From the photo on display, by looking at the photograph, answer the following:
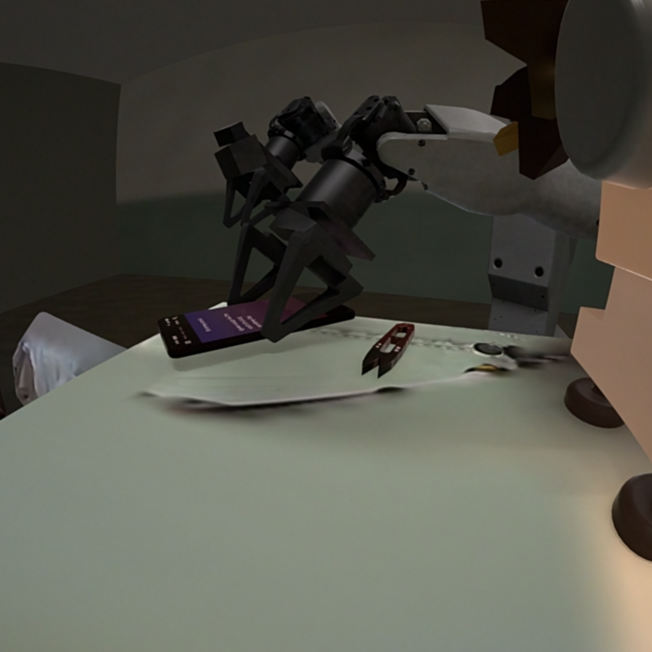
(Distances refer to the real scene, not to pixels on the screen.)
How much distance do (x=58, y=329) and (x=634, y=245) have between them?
0.836 m

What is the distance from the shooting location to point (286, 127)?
0.487m

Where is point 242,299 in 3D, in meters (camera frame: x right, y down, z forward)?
(-0.078, -0.025, 0.311)

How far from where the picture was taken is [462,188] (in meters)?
0.291

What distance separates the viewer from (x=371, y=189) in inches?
10.73

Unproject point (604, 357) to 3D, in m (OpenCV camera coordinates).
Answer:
(0.149, 0.018, 0.141)

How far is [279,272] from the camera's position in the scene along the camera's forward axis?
23.6 centimetres

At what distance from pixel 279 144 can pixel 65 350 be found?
0.597 m

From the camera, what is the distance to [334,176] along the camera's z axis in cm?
26.1

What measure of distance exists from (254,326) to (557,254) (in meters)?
0.822

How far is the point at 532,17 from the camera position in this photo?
0.105 meters

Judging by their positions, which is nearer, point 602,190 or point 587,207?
point 602,190

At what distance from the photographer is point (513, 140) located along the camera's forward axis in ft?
0.584

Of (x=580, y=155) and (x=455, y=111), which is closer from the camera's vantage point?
(x=580, y=155)

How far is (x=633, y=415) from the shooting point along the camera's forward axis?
4.12 inches

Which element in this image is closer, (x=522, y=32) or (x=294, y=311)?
(x=522, y=32)

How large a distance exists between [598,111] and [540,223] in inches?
12.53
